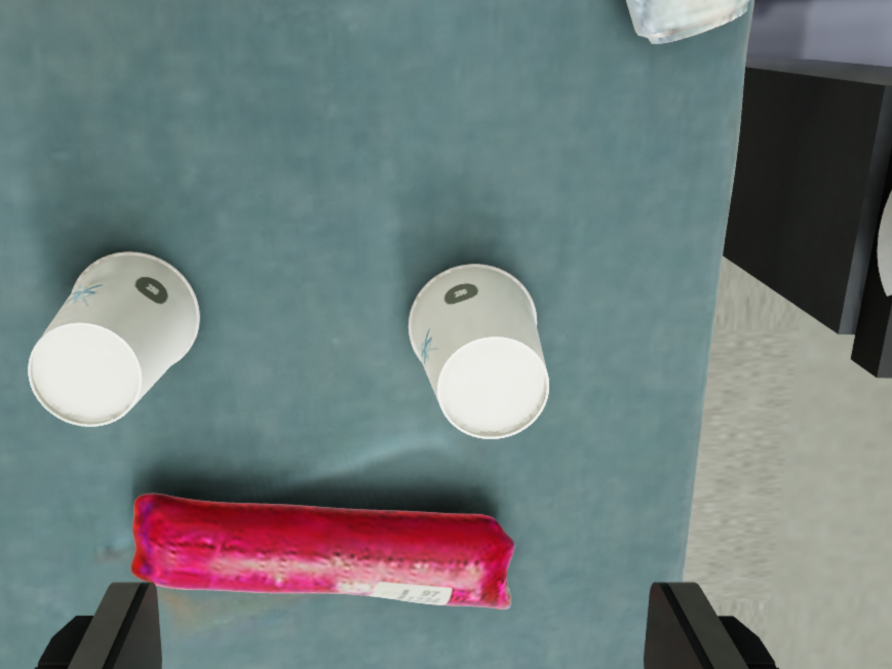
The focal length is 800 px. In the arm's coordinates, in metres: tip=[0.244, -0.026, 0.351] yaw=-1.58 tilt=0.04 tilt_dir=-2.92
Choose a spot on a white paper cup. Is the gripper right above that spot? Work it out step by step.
White paper cup: at (503, 354)
Going straight down, the gripper lands at: (382, 214)
Offset right in the picture ≈ 0.054 m
Offset up in the picture ≈ -0.049 m
Picture right, in the arm's axes = (cos(yaw), sin(yaw)) = (cos(-1.58), sin(-1.58)) = (-0.009, -1.000)
Picture up, in the arm's axes = (-sin(yaw), cos(yaw)) = (1.000, -0.009)
Move = offset right × picture right + offset up × picture up = 0.054 × (-0.009, -1.000) + (-0.049) × (1.000, -0.009) = (-0.049, -0.054) m
Target = tip + move = (0.244, -0.026) + (-0.049, -0.054) = (0.195, -0.080) m
Distance to move = √((-0.049)² + (-0.054)²) = 0.073 m
Lined up (within 0.02 m)? 0.073 ≥ 0.02, so no
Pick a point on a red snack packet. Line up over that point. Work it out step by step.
Red snack packet: at (353, 557)
Going straight down, the gripper lands at: (382, 214)
Offset right in the picture ≈ -0.016 m
Offset up in the picture ≈ -0.184 m
Picture right, in the arm's axes = (cos(yaw), sin(yaw)) = (cos(-1.58), sin(-1.58)) = (-0.009, -1.000)
Picture up, in the arm's axes = (-sin(yaw), cos(yaw)) = (1.000, -0.009)
Move = offset right × picture right + offset up × picture up = -0.016 × (-0.009, -1.000) + (-0.184) × (1.000, -0.009) = (-0.184, 0.018) m
Target = tip + move = (0.244, -0.026) + (-0.184, 0.018) = (0.060, -0.008) m
Distance to move = √((-0.184)² + 0.018²) = 0.185 m
Lined up already (within 0.02 m)? 0.185 ≥ 0.02, so no
